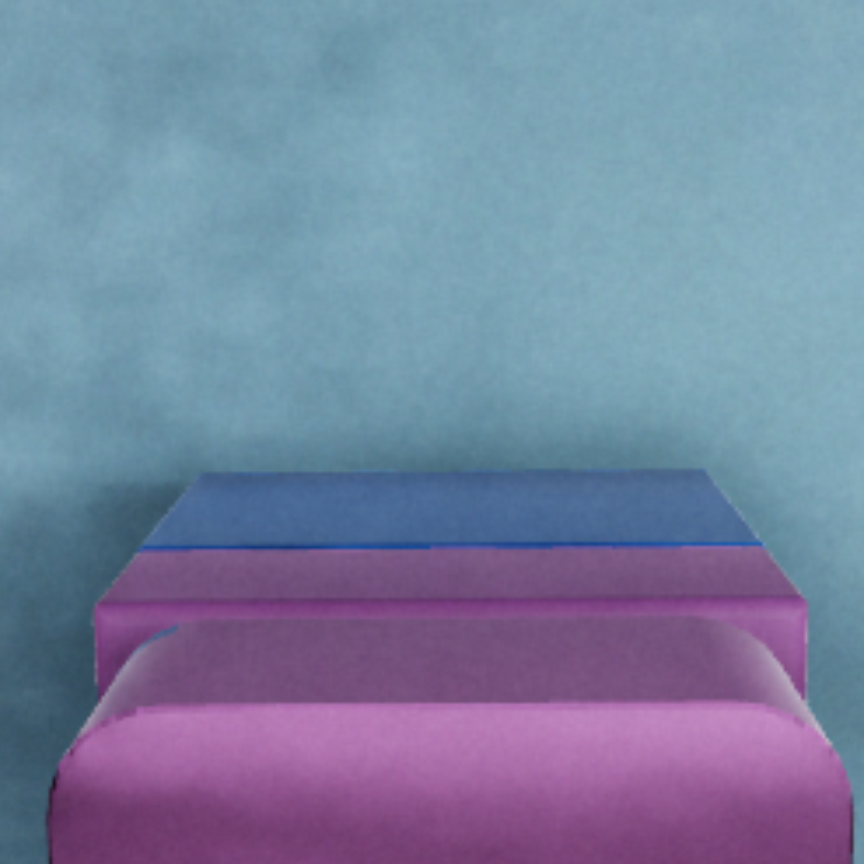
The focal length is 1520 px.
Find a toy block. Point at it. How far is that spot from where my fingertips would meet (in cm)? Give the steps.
Where the fingertips would meet: pixel (491, 858), depth ≈ 11.6 cm
Toy block: pixel (575, 512), depth ≈ 16.4 cm
Ahead = object depth − fingertip depth = 16.4 − 11.6 = 4.8 cm
Right of the fingertips ≈ 1.0 cm
Down from the fingertips ≈ -2.2 cm
Straight-line distance = √(ahead² + right² + down²) = √(4.8² + 1.0² + (-2.2)²) = 5.4 cm
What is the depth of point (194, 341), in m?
0.185
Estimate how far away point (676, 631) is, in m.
0.127
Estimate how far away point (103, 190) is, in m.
0.183
